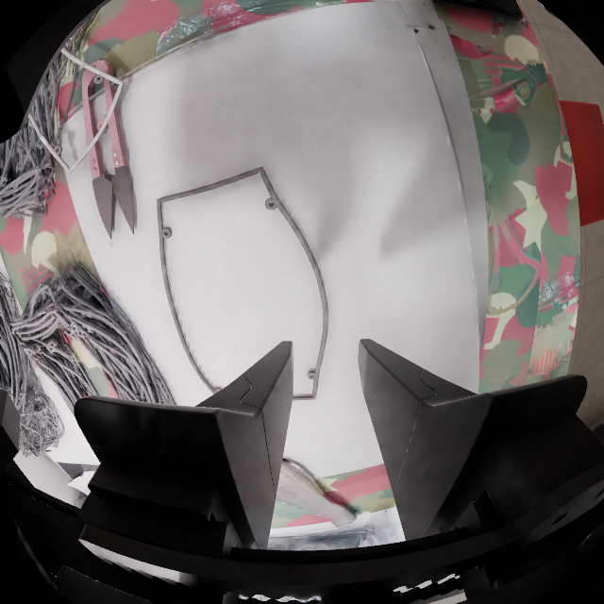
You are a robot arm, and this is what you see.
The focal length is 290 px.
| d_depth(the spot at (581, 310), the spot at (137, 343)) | 31.6 in |
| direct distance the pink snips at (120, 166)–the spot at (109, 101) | 1.6 in |
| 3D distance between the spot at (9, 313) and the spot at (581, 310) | 70.5 in |
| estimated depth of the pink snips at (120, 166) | 4.7 in |
